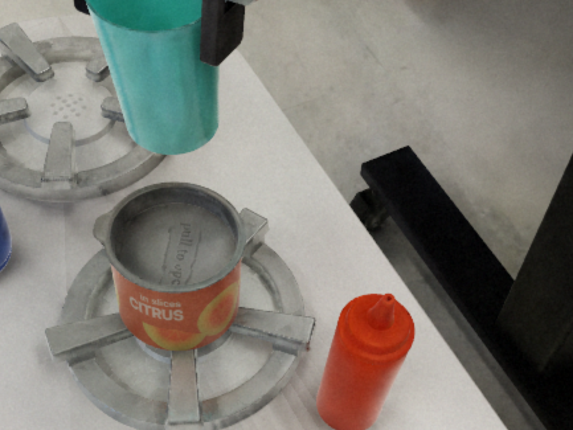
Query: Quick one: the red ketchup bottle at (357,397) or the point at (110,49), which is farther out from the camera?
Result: the red ketchup bottle at (357,397)
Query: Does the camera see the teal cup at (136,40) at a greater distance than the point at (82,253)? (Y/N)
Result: N
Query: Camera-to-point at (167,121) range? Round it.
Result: roughly 34 centimetres
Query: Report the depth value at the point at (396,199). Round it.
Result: roughly 99 centimetres
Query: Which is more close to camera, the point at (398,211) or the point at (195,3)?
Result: the point at (195,3)
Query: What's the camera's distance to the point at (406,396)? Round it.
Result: roughly 44 centimetres
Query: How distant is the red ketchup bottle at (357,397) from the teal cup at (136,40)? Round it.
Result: roughly 19 centimetres
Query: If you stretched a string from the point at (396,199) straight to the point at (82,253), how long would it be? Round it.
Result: roughly 55 centimetres
